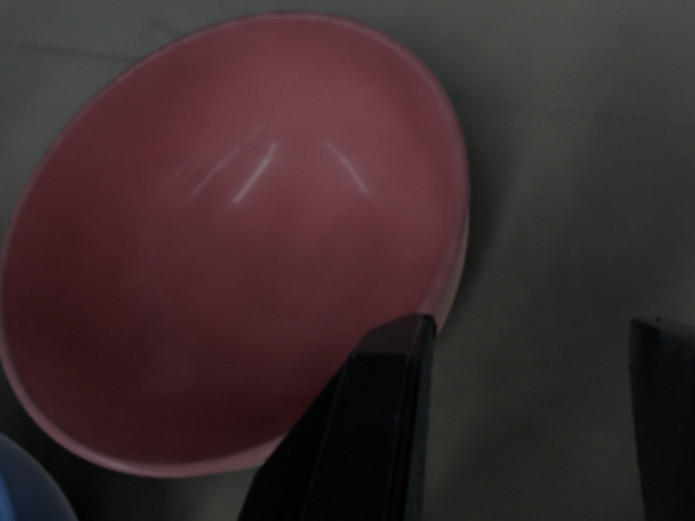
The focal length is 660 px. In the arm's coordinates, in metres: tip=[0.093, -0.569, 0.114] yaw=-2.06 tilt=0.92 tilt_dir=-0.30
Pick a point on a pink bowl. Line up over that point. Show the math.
Pink bowl: pixel (137, 352)
Going straight down, the gripper lands at: (562, 441)
Error right in the picture ≈ -0.128 m
Error up in the picture ≈ 0.021 m
Picture right, in the arm's axes = (cos(yaw), sin(yaw)) = (cos(-2.06), sin(-2.06)) = (-0.470, -0.883)
Picture up, in the arm's axes = (-sin(yaw), cos(yaw)) = (0.883, -0.470)
Move = error right × picture right + error up × picture up = -0.128 × (-0.470, -0.883) + 0.021 × (0.883, -0.470) = (0.079, 0.103) m
Goal = tip + move = (0.093, -0.569) + (0.079, 0.103) = (0.172, -0.466) m
Length of the move = √(0.079² + 0.103²) = 0.130 m
Already lined up (within 0.02 m)? 0.130 ≥ 0.02, so no
